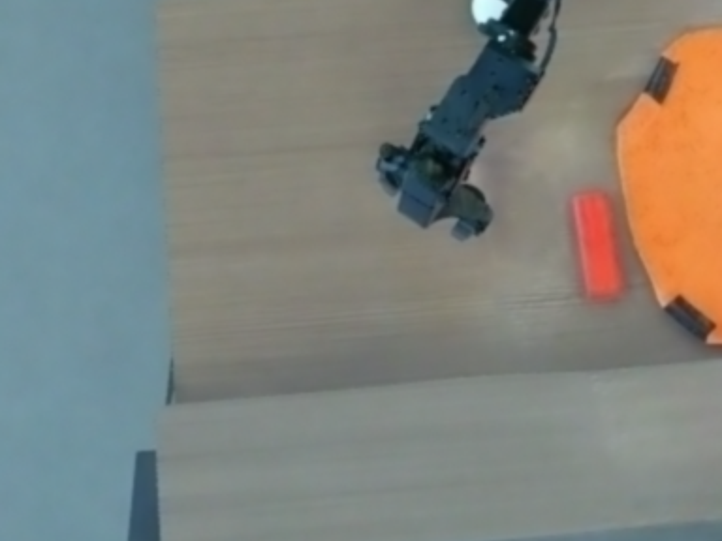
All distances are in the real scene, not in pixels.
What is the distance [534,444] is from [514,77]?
0.923ft

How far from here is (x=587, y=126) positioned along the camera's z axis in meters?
1.805

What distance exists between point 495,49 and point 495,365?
328 millimetres

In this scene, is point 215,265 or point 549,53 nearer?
point 549,53

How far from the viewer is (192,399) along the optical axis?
69.10 inches

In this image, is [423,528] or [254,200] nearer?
[423,528]

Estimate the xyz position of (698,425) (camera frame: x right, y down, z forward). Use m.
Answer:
(0.253, 0.116, 1.610)

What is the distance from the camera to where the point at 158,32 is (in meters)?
1.837

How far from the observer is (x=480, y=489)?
1603 millimetres

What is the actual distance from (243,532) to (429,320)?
266 millimetres

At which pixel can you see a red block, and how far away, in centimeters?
(593, 215), 177.0 centimeters

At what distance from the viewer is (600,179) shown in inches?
70.60

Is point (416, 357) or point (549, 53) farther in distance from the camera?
point (416, 357)

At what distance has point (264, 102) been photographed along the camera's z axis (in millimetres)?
1819

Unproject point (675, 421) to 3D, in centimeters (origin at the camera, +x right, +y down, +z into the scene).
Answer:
(23.6, 11.3, 161.2)

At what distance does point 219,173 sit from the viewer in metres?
1.803

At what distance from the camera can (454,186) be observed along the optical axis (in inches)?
61.62

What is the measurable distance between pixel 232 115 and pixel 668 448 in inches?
18.77
